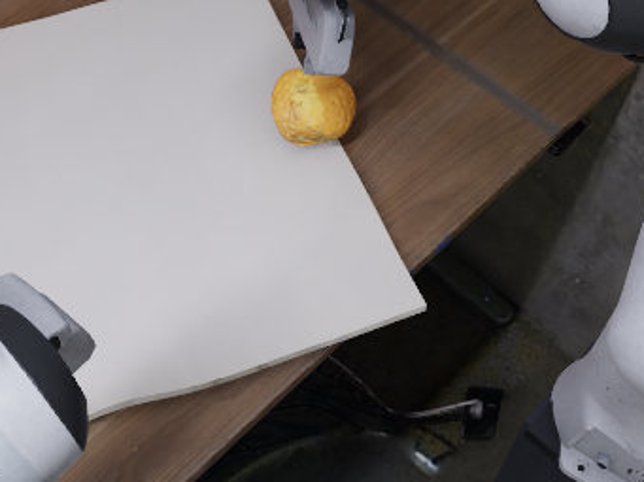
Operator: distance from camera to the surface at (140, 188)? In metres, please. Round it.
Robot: 1.3 m
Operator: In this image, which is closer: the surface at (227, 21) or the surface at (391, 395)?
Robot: The surface at (227, 21)
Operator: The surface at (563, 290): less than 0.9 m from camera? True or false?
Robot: False
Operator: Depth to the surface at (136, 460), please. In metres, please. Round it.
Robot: 1.1 m
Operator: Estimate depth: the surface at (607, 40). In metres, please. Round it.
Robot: 0.6 m
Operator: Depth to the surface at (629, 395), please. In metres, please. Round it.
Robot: 1.0 m
